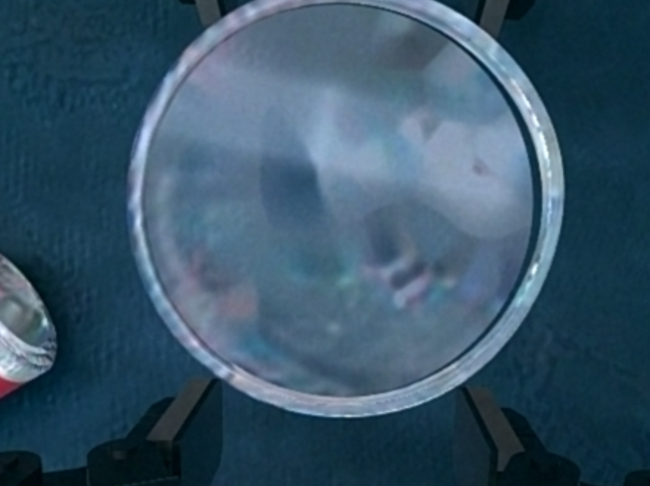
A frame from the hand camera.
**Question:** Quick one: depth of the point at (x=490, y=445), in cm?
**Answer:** 12.1 centimetres

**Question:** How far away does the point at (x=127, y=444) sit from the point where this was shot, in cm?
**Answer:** 11.5 centimetres

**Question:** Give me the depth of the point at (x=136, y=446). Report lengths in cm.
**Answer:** 11.4 centimetres

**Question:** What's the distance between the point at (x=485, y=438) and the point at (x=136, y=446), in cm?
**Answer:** 6.5 centimetres

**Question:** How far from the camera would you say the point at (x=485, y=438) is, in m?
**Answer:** 0.124 metres

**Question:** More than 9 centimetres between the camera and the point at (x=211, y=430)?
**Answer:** yes

